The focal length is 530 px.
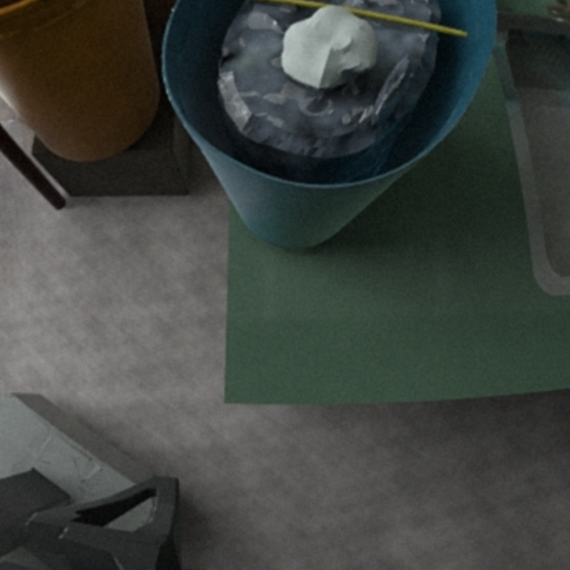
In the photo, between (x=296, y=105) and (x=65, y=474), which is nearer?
(x=296, y=105)

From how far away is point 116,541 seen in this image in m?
0.18

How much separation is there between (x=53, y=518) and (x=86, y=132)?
1053 millimetres

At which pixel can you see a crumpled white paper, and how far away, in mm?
[329, 43], 320 mm

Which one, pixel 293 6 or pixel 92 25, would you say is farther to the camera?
pixel 92 25

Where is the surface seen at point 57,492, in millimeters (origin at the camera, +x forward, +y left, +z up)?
(1126, 525, -508)

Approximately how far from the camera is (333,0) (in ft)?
1.20

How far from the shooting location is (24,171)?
1.27 meters

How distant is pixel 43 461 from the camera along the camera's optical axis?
1172 millimetres

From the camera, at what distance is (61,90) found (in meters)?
0.90

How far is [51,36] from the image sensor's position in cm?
74.6

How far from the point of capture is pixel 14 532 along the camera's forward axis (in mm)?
875

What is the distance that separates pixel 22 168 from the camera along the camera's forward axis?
4.116 ft

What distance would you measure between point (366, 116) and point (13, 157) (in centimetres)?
114.1

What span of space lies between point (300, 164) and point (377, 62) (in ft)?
0.31

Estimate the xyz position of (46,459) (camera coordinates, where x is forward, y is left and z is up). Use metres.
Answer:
(1.174, 0.573, -0.443)

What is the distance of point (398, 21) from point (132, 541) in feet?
1.21

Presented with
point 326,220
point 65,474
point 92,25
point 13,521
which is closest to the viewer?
point 326,220
